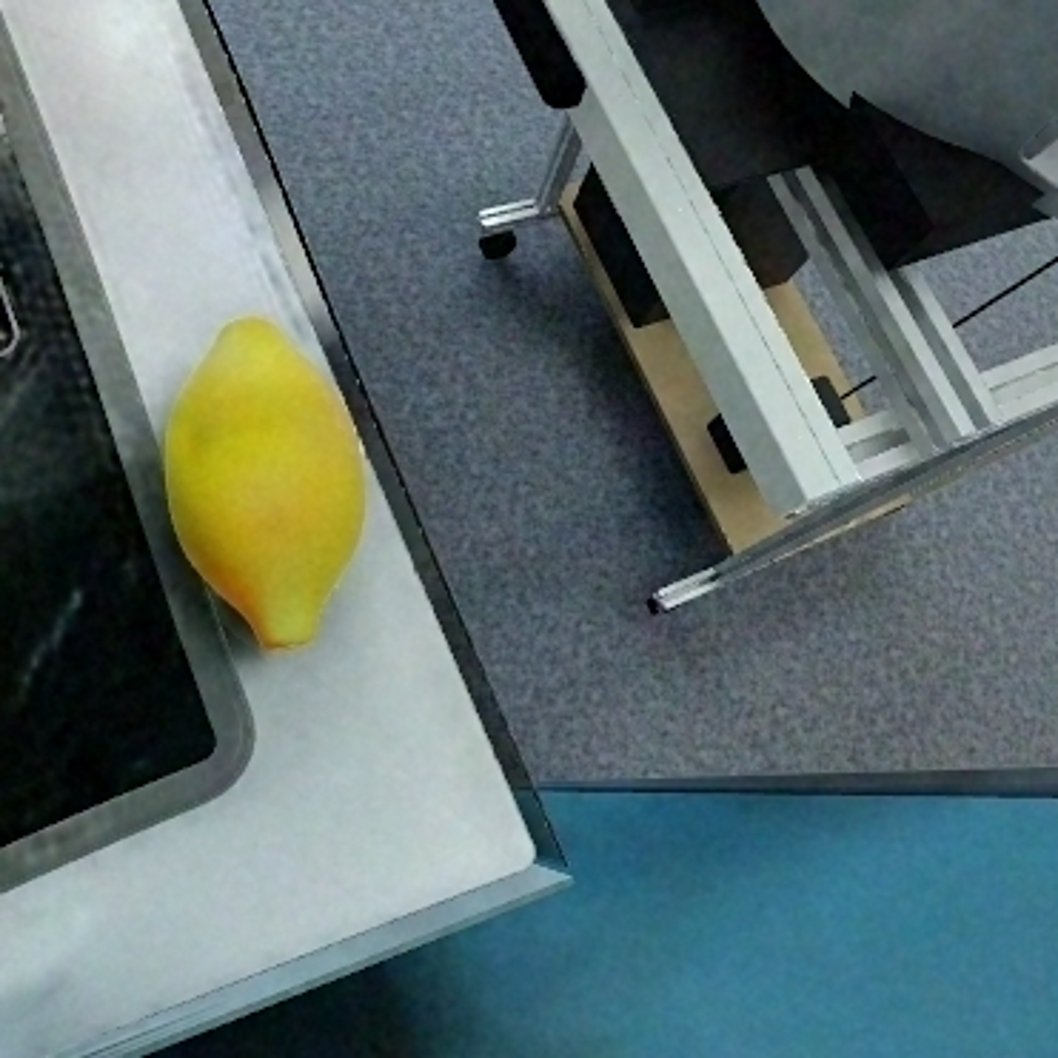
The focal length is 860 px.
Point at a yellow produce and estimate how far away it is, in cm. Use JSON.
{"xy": [238, 526], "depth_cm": 15.9}
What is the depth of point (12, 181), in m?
0.202
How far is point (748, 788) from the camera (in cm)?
37.5
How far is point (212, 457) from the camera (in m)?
0.161
